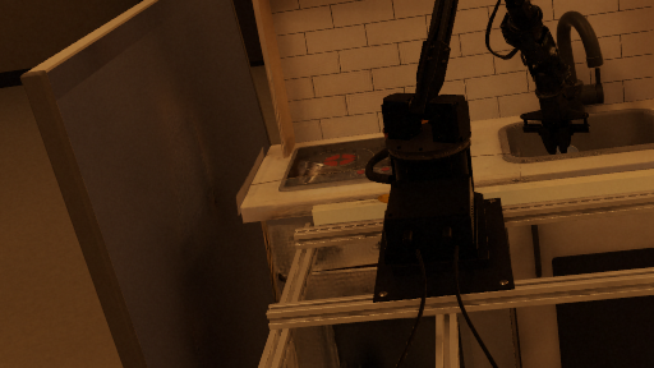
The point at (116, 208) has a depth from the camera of 4.3 ft.
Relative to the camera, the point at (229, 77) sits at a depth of 6.6 ft.
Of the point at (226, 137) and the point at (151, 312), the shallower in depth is the point at (151, 312).
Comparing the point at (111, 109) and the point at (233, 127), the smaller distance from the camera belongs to the point at (111, 109).
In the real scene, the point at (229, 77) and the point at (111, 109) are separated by 2.2 ft, point to point.
